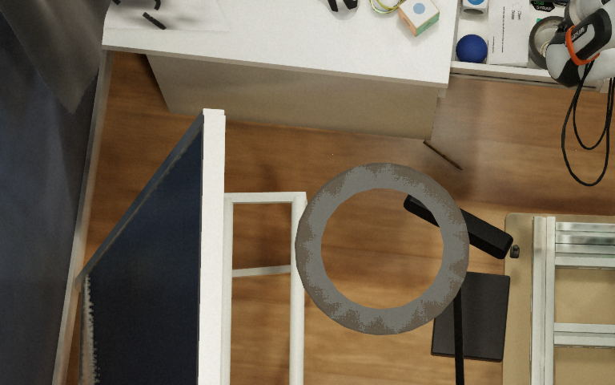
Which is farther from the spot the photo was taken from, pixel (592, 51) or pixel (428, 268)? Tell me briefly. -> Pixel (428, 268).
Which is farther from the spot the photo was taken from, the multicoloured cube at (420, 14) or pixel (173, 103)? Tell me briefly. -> Pixel (173, 103).
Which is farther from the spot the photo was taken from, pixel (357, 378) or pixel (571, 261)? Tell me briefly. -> Pixel (357, 378).
